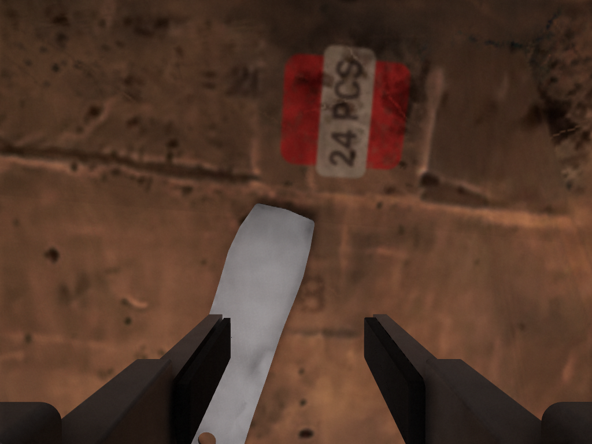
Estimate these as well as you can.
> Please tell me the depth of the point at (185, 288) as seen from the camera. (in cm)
15.3 cm
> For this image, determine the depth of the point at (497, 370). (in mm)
160 mm
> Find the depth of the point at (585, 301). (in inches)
6.1 in
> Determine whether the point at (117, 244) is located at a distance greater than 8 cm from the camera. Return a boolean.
true
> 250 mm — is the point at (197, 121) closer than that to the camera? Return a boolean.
true
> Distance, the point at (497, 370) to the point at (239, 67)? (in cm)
16.2 cm
